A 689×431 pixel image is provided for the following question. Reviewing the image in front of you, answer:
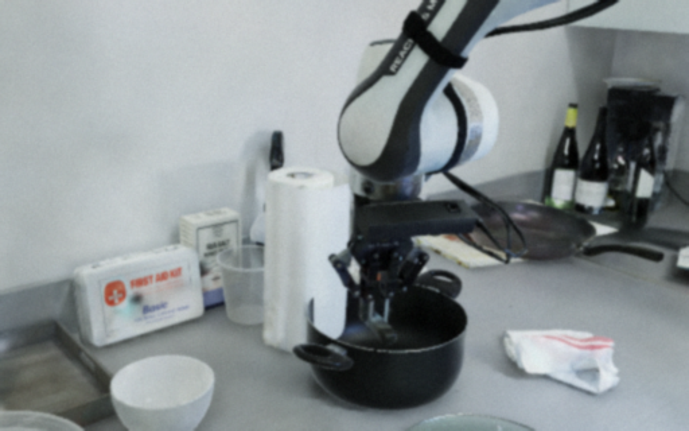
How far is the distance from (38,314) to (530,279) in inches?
37.38

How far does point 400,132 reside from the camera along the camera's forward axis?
0.656 meters

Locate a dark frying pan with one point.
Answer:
[563, 226]

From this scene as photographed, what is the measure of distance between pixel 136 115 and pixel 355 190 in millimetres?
522

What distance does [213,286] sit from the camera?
50.63 inches

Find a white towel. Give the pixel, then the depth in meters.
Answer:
[530, 346], 1.102 meters

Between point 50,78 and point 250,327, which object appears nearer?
point 50,78

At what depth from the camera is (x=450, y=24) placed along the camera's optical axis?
23.88 inches

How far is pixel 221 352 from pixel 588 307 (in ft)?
2.311

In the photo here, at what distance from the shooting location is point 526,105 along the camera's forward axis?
1912 millimetres

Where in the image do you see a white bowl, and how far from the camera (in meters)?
(162,398), 0.978 meters

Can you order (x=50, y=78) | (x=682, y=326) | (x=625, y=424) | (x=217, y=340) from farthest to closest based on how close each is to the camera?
(x=682, y=326) > (x=217, y=340) > (x=50, y=78) > (x=625, y=424)

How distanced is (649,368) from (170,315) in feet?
2.614

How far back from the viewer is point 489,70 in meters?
1.767

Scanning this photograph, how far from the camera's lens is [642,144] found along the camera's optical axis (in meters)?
2.013

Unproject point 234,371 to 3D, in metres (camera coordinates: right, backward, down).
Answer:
(-0.169, -1.095, 0.240)

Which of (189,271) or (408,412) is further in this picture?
(189,271)

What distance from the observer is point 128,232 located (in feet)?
4.030

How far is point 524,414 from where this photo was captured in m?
1.012

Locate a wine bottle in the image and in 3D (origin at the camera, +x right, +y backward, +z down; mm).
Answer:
(559, 193), at (594, -1961, -61)

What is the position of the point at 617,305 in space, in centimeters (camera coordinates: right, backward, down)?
(53.1, -138.1, 17.4)
